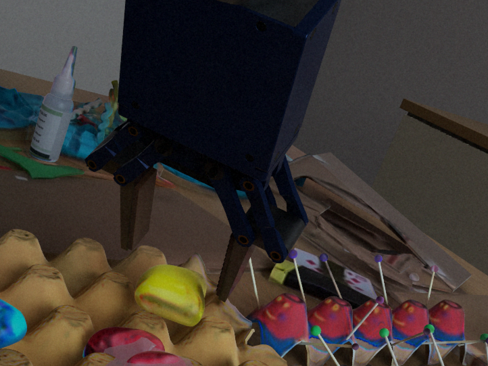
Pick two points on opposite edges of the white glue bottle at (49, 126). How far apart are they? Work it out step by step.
Real size ≈ 3.2 cm
Opposite edges: (36, 123), (66, 132)
Apparent size = √((66 − 36)² + (132 − 123)²) = 31 px
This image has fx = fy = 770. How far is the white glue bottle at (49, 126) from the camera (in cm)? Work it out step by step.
Depth = focal length × real size / apparent size = 770 × 3.2 / 31 = 79.5 cm
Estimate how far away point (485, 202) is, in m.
1.468
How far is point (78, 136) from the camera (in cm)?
92.5
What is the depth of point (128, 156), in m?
0.422
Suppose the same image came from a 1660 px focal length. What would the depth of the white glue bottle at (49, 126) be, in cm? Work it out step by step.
Depth = focal length × real size / apparent size = 1660 × 3.2 / 31 = 171.4 cm
